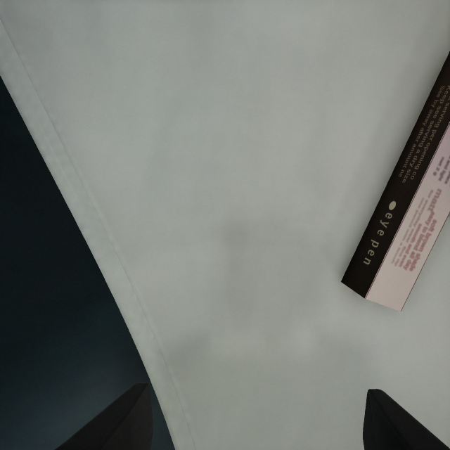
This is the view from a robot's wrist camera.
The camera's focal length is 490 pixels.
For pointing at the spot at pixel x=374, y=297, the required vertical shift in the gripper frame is down.
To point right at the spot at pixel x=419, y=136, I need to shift 3 in to the right and 1 in up.
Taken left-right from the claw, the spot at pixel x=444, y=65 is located 3 in to the right.
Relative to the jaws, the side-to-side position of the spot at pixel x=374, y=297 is 2 in to the right.
